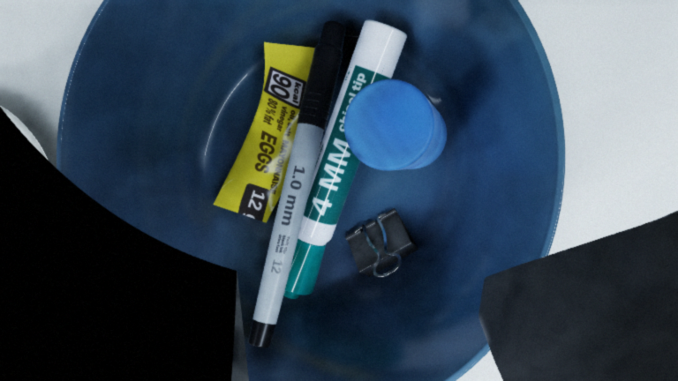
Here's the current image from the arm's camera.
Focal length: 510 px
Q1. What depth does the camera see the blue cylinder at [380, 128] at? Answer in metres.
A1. Approx. 0.160 metres.

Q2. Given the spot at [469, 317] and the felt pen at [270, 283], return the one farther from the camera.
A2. The felt pen at [270, 283].

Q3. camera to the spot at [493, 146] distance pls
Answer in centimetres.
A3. Approx. 18.5 centimetres.

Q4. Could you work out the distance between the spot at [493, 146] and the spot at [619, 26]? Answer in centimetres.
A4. Approx. 7.1 centimetres.

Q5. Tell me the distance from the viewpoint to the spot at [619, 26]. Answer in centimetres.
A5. Approx. 19.6 centimetres.

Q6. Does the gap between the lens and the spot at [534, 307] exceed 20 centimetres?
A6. No.

